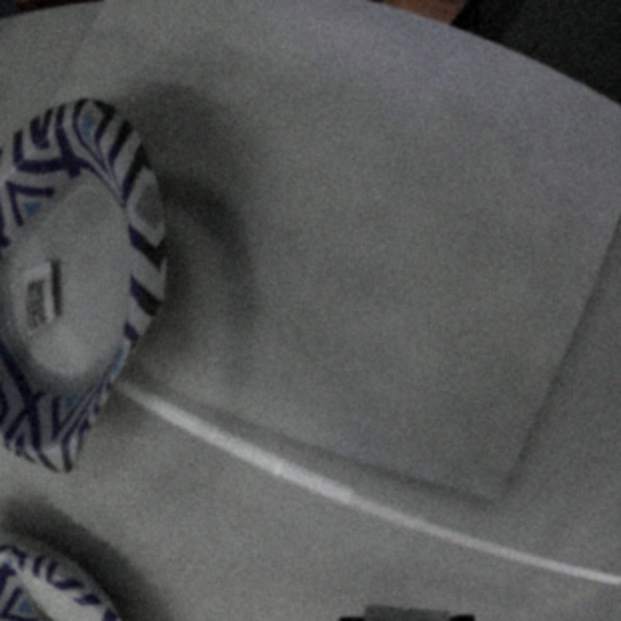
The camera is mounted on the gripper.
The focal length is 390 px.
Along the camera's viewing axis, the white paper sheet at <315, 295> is 5.5 inches out.
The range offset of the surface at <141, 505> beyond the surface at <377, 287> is 0.9 inches.
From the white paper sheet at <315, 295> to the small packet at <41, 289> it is 5.2 inches.
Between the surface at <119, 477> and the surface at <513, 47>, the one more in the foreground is the surface at <119, 477>.
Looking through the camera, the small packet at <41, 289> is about 6.1 inches away.
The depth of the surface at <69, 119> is 4.7 inches.
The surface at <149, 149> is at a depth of 6.0 inches.
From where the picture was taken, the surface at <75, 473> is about 6.6 inches away.
